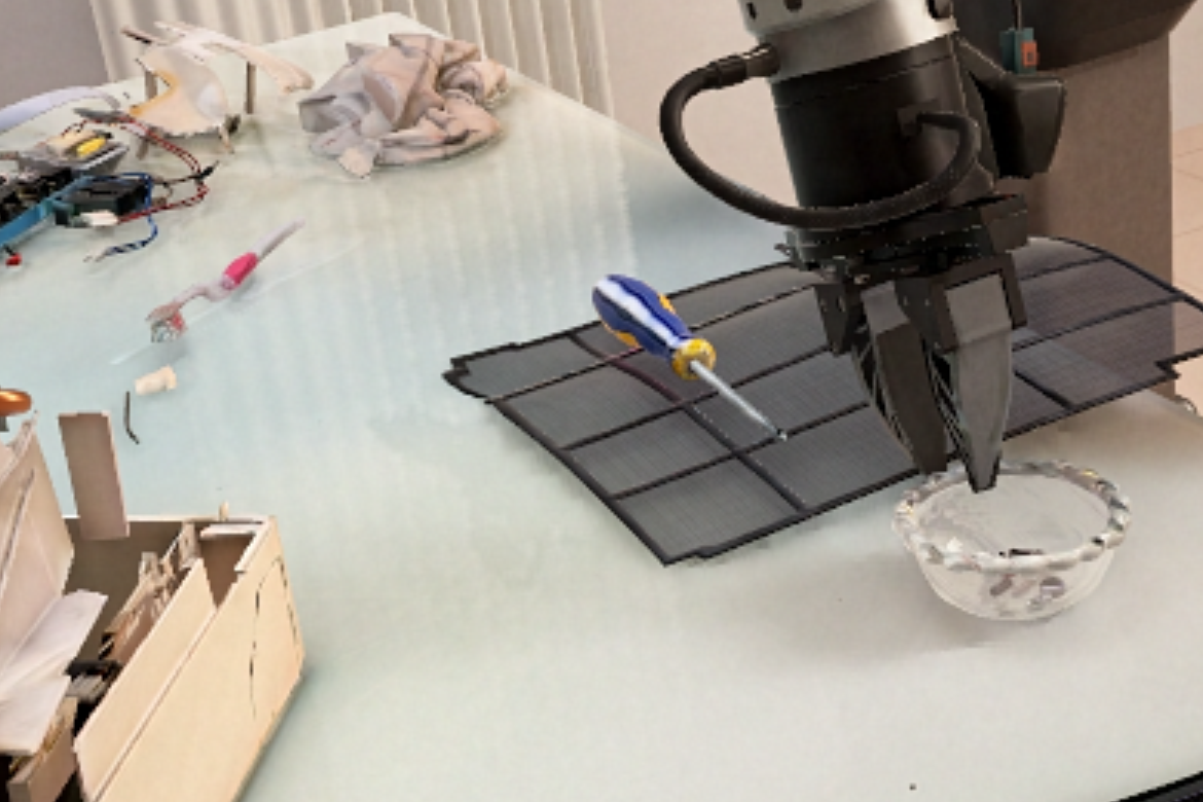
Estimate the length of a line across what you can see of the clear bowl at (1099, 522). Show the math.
Actual size ≈ 8.1 cm
Opposite edges: (904, 538), (1125, 538)
Apparent size = 1125 - 904 = 221 px
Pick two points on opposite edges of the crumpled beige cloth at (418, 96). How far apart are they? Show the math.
Actual size ≈ 14.7 cm
Opposite edges: (299, 120), (508, 79)
Apparent size = √((508 - 299)² + (120 - 79)²) = 213 px
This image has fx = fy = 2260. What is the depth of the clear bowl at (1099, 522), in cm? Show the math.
Distance = focal length × actual size / apparent size = 2260 × 8.1 / 221 = 82.8 cm
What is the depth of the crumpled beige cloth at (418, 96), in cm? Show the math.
Distance = focal length × actual size / apparent size = 2260 × 14.7 / 213 = 156.0 cm
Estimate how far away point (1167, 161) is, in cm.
128.6
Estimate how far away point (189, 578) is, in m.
0.81
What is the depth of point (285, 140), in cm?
155.8
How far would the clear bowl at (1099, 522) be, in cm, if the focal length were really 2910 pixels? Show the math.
Distance = focal length × actual size / apparent size = 2910 × 8.1 / 221 = 106.7 cm
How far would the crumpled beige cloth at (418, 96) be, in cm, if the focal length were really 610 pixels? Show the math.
Distance = focal length × actual size / apparent size = 610 × 14.7 / 213 = 42.1 cm
